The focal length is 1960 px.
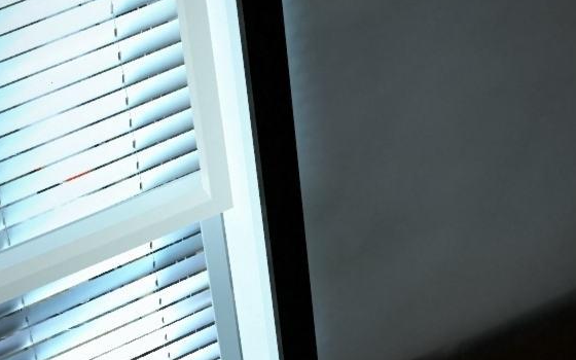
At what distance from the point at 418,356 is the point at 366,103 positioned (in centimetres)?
63.6

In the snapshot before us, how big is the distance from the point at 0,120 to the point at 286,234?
0.46 metres

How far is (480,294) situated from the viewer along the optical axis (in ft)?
11.52

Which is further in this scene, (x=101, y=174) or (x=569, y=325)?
(x=569, y=325)

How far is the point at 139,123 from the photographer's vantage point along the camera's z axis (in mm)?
2971

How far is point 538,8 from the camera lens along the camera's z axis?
3.14 m

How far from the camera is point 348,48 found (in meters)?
3.00

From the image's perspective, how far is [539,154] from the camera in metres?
3.36

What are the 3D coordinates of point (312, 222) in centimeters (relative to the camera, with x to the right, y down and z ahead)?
(3.9, 6.9, 318.8)

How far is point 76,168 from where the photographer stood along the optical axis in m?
2.96

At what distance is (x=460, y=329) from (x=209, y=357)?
1.582ft

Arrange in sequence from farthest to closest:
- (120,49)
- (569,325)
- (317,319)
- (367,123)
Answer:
(569,325), (317,319), (367,123), (120,49)

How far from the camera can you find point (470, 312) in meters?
3.53

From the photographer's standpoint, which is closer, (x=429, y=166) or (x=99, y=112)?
(x=99, y=112)

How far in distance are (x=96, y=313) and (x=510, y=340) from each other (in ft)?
2.85

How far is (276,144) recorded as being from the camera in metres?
2.83

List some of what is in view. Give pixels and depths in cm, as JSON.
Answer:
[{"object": "window blind", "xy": [69, 19], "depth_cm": 277.9}]

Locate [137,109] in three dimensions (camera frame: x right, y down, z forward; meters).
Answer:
(-0.225, -0.105, 2.941)
